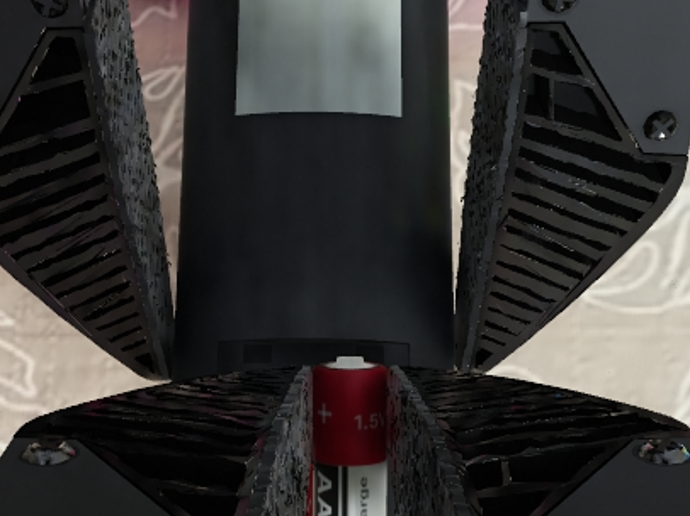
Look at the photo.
The depth of the black remote at column 305, row 151 is 7.3 inches.
From the black remote at column 305, row 151 to pixel column 250, row 209 it is 0.5 inches.
As the crow flies, pixel column 318, row 418 to pixel column 315, row 326 is 1.0 inches.
The depth at pixel column 318, row 418 is 5.9 inches.
Of pixel column 542, row 477 and pixel column 441, row 158, the one farther from the camera is pixel column 441, row 158.
